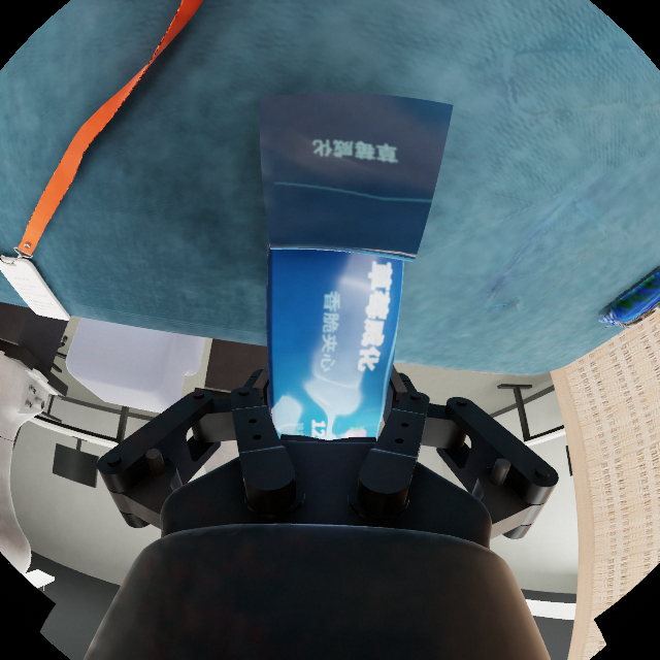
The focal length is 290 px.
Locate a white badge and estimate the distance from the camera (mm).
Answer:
(31,285), 161 mm

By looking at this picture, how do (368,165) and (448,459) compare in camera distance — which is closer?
(368,165)

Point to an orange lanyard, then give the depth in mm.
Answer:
(60, 177), 97 mm

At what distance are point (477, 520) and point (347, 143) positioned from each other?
0.097 m

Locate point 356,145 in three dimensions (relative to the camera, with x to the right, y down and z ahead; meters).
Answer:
(0.007, -0.046, 0.063)

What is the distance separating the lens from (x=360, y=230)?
7.3 cm

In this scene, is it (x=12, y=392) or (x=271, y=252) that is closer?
(x=271, y=252)

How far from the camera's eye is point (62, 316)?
209mm

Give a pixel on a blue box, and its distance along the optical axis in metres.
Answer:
(344, 233), 0.076 metres

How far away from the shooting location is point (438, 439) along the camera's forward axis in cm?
10.6

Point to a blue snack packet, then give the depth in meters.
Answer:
[624, 308], 0.195 meters

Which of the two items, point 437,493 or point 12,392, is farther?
point 12,392

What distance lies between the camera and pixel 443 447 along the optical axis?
0.348 feet

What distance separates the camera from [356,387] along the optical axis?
0.123m

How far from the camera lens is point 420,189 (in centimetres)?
6.2

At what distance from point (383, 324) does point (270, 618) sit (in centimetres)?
10.6

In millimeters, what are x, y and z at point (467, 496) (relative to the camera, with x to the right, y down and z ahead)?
(35, 42, 59)

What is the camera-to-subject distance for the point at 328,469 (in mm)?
72

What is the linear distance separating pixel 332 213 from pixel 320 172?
0.012 metres

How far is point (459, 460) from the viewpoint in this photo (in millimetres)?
98

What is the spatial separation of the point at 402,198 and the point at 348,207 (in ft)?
0.048
